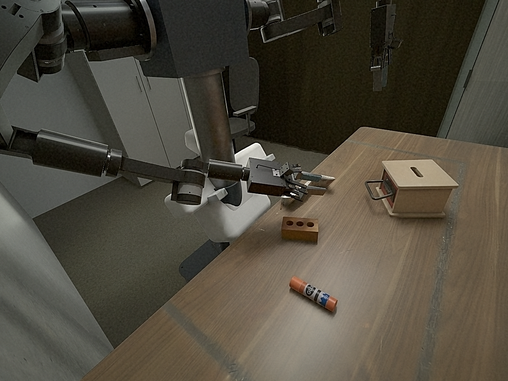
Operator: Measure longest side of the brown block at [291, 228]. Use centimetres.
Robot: 9.9
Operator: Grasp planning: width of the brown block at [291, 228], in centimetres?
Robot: 6.6
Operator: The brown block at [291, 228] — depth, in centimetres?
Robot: 66.6
